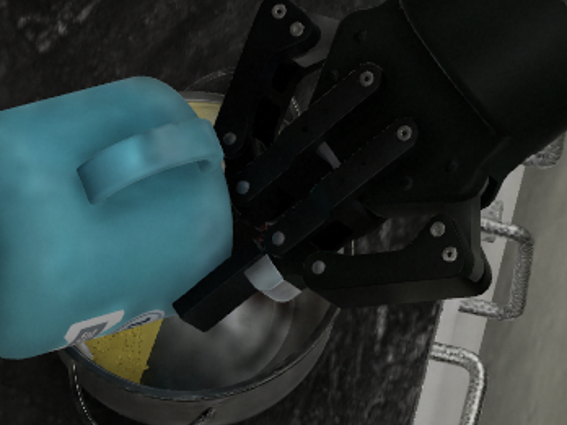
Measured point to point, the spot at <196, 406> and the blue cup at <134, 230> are 0.12 m apart.
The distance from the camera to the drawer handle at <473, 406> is 1.69 m.
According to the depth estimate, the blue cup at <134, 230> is 1.42 m from the camera.
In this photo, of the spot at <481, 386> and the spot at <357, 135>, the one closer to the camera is the spot at <357, 135>.
